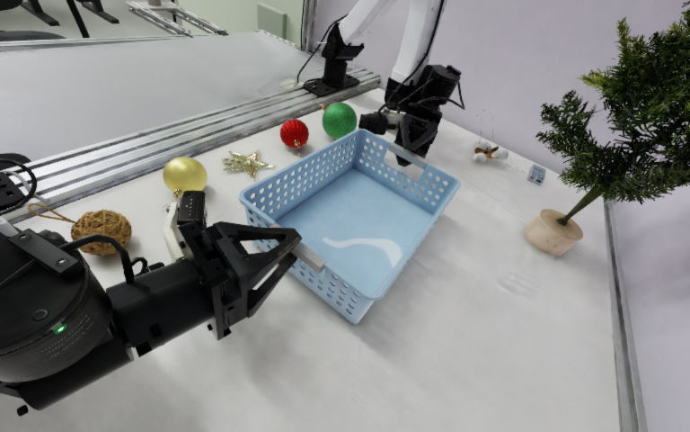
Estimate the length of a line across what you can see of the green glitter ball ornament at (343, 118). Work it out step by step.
True span ≈ 7.5 cm
Opposite edges: (322, 122), (356, 117)
Apparent span = sqrt((356 - 322)^2 + (122 - 117)^2) = 34 px
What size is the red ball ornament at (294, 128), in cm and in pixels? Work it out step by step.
True span ≈ 5.7 cm
Opposite edges: (294, 118), (294, 148)
Apparent span = 148 - 118 = 30 px
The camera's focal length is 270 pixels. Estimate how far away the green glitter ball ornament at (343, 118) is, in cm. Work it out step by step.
Depth = focal length * true span / apparent span = 270 * 7.5 / 34 = 59.6 cm
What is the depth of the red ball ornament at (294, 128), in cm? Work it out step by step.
Depth = focal length * true span / apparent span = 270 * 5.7 / 30 = 51.3 cm
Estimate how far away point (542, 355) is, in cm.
35.8
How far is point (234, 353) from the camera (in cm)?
28.8
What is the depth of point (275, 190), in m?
0.384
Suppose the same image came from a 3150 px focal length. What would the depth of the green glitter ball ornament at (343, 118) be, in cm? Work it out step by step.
Depth = focal length * true span / apparent span = 3150 * 7.5 / 34 = 694.9 cm
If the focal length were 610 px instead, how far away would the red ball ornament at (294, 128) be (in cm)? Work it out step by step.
Depth = focal length * true span / apparent span = 610 * 5.7 / 30 = 115.9 cm
